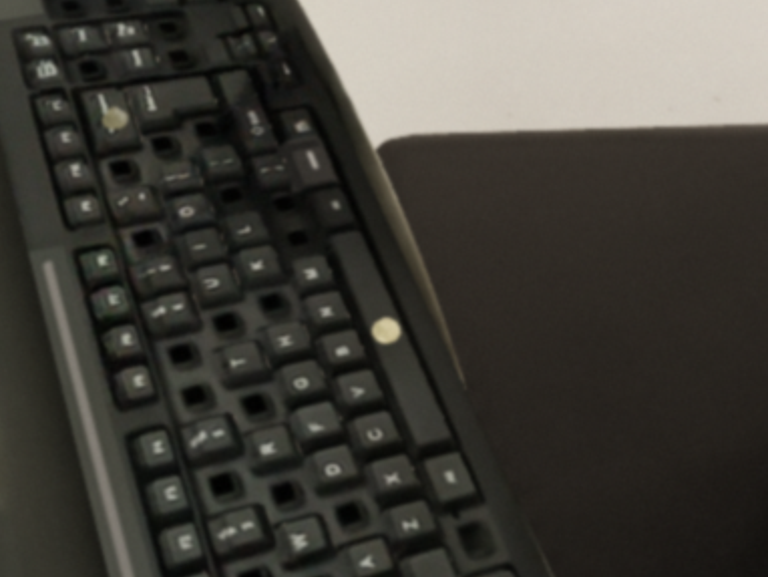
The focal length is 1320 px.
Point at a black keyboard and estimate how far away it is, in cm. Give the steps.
Position in the image: (332, 439)
Opposite edges: (52, 351), (405, 263)
Size in the image = √((405 - 52)² + (351 - 263)²) = 364 px
True size ≈ 14.2 cm
Depth = focal length · true size / size in the image = 1320 · 14.2 / 364 = 51.5 cm
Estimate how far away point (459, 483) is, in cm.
46.9
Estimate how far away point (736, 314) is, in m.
0.76
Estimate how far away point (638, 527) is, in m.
0.67
